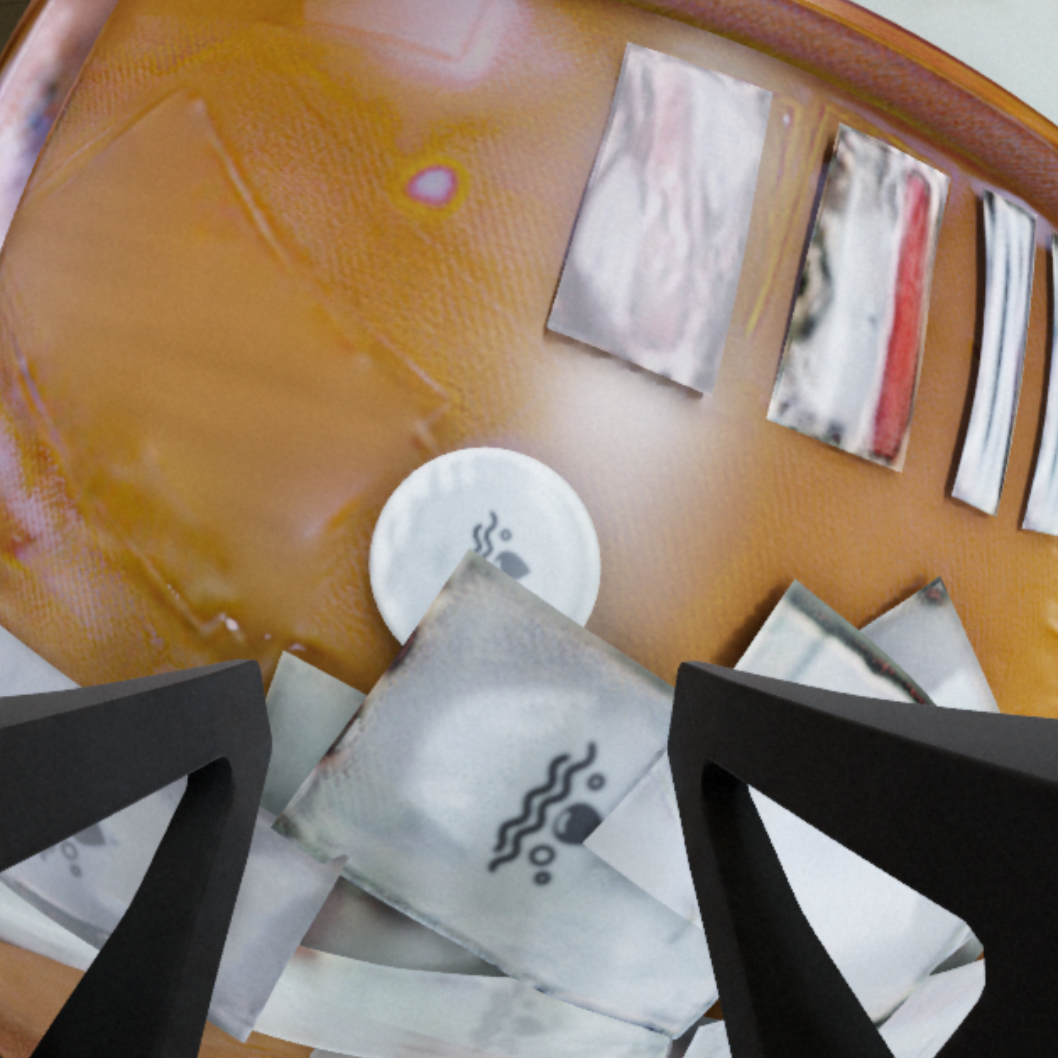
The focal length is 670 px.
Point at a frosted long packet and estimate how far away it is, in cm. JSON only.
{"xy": [298, 1008], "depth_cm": 12.4}
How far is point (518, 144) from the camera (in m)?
0.127
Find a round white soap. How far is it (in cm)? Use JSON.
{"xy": [413, 558], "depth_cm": 12.2}
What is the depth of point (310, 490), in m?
0.130
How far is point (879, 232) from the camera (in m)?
0.120
